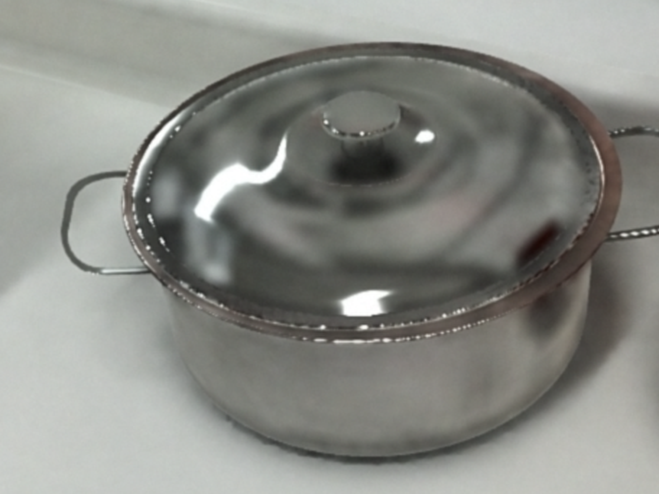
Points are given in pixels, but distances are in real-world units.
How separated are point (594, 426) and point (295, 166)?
0.08 m

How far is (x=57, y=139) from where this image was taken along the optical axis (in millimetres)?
345

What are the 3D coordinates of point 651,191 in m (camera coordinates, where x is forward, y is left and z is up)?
(0.302, -0.075, 0.013)

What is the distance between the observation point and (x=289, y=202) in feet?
0.79

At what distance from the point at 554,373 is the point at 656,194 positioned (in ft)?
0.22

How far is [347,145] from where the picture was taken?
25.0cm

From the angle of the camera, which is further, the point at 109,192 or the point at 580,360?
the point at 109,192

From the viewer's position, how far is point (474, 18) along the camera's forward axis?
390mm

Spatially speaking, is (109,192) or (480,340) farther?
(109,192)

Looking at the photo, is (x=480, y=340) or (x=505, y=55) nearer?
(x=480, y=340)

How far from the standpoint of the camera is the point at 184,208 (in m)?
0.25

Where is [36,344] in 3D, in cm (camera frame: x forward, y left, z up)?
(28.4, 6.4, -2.1)

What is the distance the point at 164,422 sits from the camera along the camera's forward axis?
0.26 m

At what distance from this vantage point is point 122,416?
26.5 cm

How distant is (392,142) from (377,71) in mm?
28

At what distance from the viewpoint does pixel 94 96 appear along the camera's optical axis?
360mm
